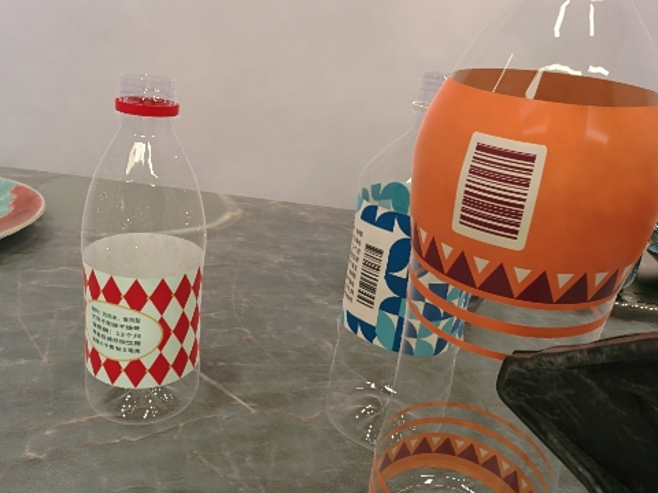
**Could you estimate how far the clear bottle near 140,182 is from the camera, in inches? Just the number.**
9.6

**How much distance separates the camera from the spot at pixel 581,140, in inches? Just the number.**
4.7

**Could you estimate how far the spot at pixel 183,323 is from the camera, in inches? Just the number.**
10.8

